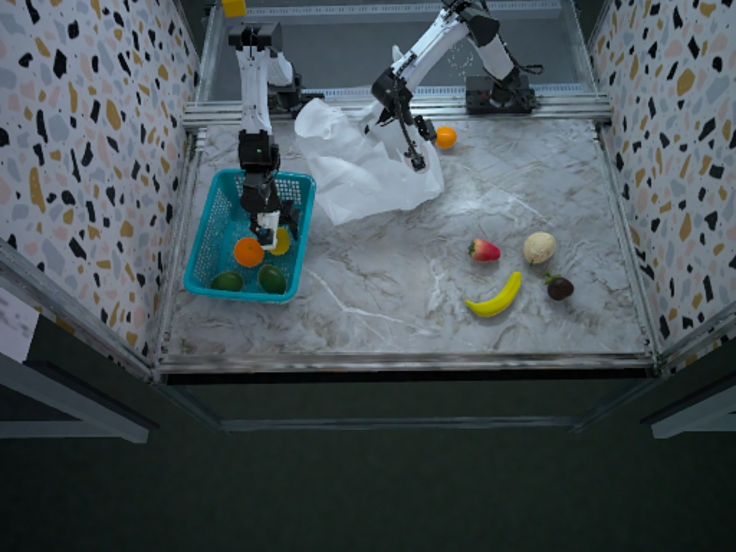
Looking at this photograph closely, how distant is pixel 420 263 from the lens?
1.344 meters

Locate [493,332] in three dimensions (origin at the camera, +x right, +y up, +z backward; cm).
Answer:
(29.3, -13.2, -125.6)

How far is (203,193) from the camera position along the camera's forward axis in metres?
1.459

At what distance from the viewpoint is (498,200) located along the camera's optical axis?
142.5cm

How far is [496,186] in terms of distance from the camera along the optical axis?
1.446 metres

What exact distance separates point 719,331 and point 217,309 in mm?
1066

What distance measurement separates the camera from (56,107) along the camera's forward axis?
3.284ft

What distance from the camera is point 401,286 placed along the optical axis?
131.6 centimetres

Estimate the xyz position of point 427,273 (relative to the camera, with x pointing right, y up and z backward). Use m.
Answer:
(0.147, 0.005, -1.330)

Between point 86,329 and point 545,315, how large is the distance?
97.7 cm

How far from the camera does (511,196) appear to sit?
4.691 ft

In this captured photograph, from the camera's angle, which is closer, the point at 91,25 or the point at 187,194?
the point at 91,25

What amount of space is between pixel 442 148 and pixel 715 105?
0.647 metres

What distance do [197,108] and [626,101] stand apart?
47.98 inches

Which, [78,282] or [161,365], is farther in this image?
[161,365]

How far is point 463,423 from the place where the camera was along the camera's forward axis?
1.758 metres

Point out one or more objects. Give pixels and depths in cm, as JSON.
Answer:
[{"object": "white plastic bag", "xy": [374, 171], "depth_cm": 130.7}, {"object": "large orange", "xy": [243, 253], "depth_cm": 130.6}, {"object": "yellow banana", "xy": [489, 309], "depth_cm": 125.4}, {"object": "dark green avocado", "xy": [279, 285], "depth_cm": 127.0}, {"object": "cream colored pear", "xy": [544, 242], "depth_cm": 129.4}, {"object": "dark purple mangosteen", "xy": [555, 282], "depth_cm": 125.3}]
